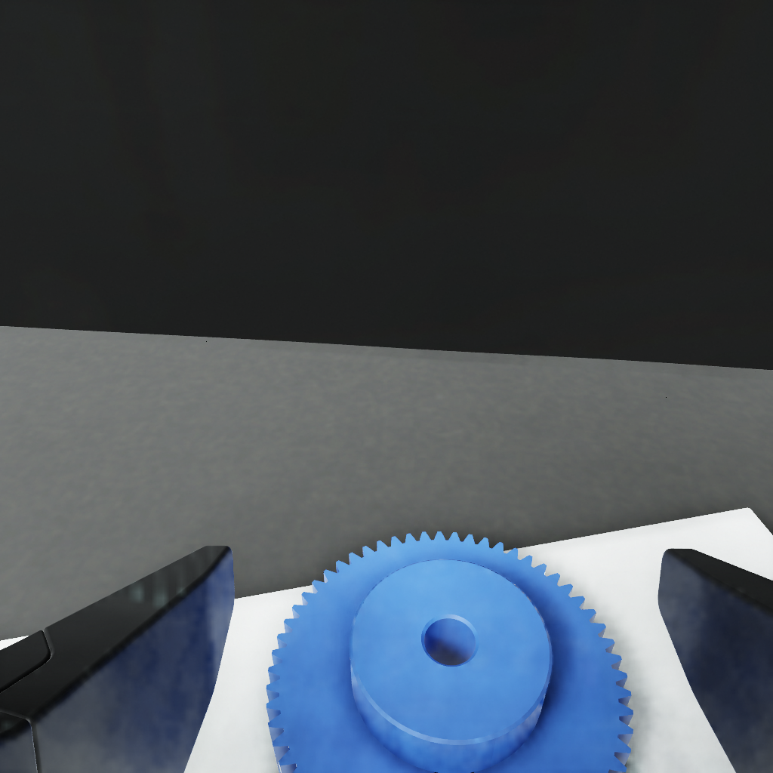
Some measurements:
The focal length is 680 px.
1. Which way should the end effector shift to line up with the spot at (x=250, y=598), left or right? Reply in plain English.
To bring the tool in line with the spot at (x=250, y=598), nudge it left.
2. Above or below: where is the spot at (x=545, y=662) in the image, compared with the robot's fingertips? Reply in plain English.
In the image, the spot at (x=545, y=662) is below the robot's fingertips.
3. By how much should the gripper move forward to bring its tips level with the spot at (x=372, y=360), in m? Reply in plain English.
Along the tool axis, the spot at (x=372, y=360) sits beyond the tool tip by 0.118 meters.
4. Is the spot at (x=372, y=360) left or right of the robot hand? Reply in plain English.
In the photo, the spot at (x=372, y=360) is found to the left of the gripper.
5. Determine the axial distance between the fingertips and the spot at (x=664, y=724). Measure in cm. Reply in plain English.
Along the tool axis, the spot at (x=664, y=724) sits beyond the tool tip by 0.6 centimeters.
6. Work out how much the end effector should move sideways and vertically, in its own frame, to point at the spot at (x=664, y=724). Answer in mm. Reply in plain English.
To center the spot at (x=664, y=724) on the tool axis, the gripper moves 40 millimeters to the right and 32 millimeters down.
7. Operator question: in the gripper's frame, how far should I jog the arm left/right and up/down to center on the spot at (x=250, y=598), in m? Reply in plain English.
To line the gripper up with the spot at (x=250, y=598) in its own frame, it should move 0.038 meters to the left and 0.021 meters down.
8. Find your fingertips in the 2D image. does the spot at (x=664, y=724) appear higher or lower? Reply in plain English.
In the 2D image, the spot at (x=664, y=724) appears lower than the fingertips.
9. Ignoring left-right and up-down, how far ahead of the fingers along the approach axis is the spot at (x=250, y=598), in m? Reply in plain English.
The spot at (x=250, y=598) lies ahead of the gripper tips, along the gripper axis, by 0.030 meters.
